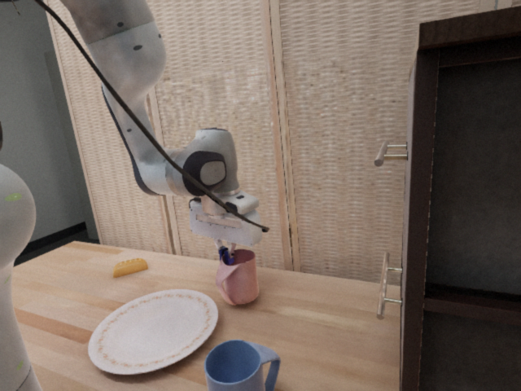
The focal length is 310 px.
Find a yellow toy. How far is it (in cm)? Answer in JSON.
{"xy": [122, 270], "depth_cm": 89.9}
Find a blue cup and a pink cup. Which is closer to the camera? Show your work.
Blue cup: at (233, 355), depth ≈ 46.3 cm
Pink cup: at (242, 274), depth ≈ 68.5 cm
Depths: 46.3 < 68.5
Closer to the camera: blue cup
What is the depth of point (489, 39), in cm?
21.1
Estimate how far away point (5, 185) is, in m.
0.240
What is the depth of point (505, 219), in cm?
25.5
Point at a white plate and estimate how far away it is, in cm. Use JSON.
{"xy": [134, 328], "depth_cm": 65.5}
